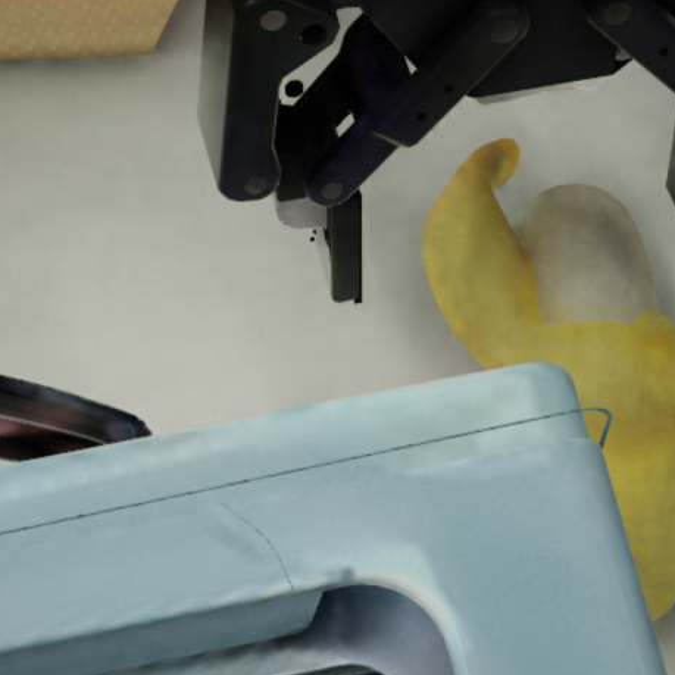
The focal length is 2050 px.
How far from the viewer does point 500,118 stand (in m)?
0.594

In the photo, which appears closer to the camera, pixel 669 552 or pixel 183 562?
pixel 183 562

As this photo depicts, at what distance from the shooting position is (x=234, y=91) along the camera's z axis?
43.8cm

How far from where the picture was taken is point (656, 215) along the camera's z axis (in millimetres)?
582

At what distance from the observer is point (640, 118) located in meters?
0.595

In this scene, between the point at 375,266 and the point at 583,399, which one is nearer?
the point at 583,399

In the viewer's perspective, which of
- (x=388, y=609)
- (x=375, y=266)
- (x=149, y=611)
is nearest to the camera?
(x=149, y=611)

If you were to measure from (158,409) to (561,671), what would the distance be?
25.8cm

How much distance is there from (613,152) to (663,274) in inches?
1.61

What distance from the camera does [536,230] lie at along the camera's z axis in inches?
21.09

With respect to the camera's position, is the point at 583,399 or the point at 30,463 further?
the point at 583,399

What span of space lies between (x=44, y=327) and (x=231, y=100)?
142mm

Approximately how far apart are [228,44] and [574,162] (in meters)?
0.182

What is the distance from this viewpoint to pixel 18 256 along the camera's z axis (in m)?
0.570

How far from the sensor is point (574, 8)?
446 millimetres

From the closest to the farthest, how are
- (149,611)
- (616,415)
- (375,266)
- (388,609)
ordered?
(149,611), (388,609), (616,415), (375,266)

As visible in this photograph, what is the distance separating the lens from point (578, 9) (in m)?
0.446

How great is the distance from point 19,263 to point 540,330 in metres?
0.151

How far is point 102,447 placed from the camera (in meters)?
0.324

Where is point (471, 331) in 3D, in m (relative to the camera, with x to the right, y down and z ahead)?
(0.034, -0.001, 0.521)

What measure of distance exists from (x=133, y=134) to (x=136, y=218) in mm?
28

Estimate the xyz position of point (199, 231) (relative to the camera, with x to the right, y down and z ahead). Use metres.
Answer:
(-0.039, -0.030, 0.575)

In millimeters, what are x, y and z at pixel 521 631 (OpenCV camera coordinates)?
(28, 44, 311)
